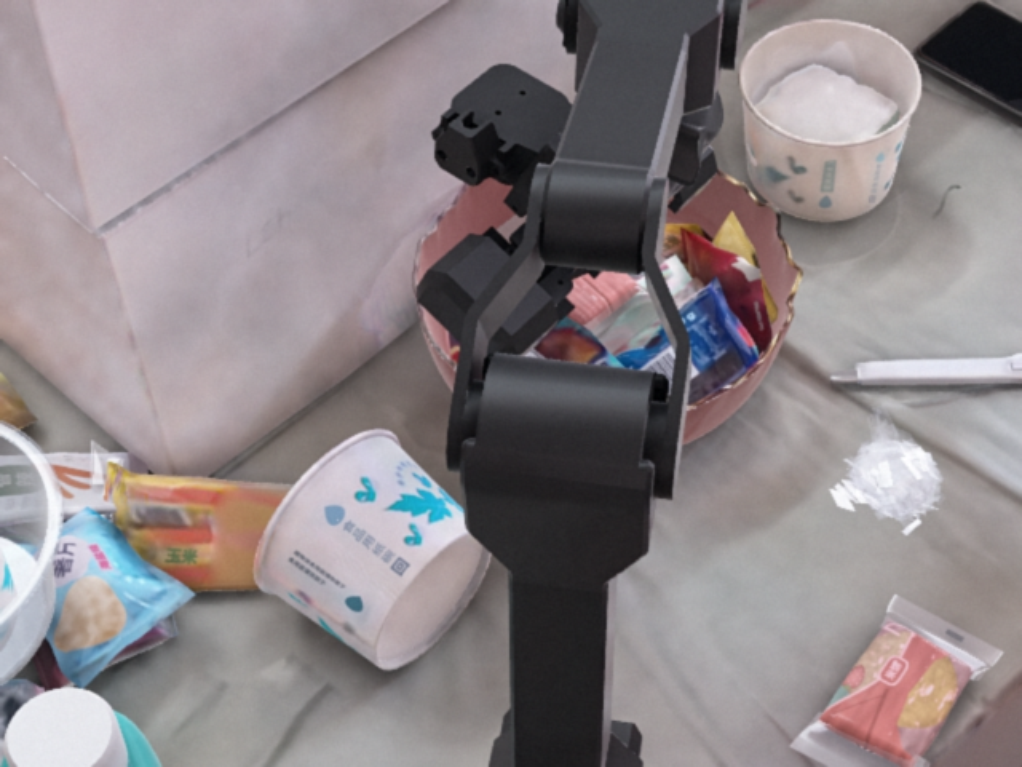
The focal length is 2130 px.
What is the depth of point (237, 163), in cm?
112.2
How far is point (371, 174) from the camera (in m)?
1.21
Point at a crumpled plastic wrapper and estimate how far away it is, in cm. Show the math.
Location: (887, 460)
Opposite edges: (857, 453), (945, 499)
Size in the image = sqrt((945 - 857)^2 + (499 - 453)^2) = 99 px
True size ≈ 5.6 cm
Distance = focal length * true size / size in the image = 2130 * 5.6 / 99 = 120.5 cm
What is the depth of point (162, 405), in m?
1.18
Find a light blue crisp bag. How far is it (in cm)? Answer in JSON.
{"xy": [118, 603], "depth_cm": 114.4}
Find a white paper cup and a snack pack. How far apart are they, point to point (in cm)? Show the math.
White paper cup: at (417, 568), depth ≈ 109.4 cm
Snack pack: at (867, 713), depth ≈ 112.1 cm
Offset in the image plane ≈ 24.8 cm
Depth offset = 112.1 - 109.4 = 2.7 cm
Total distance = sqrt(offset in the image plane^2 + depth offset^2) = sqrt(24.8^2 + 2.7^2) = 24.9 cm
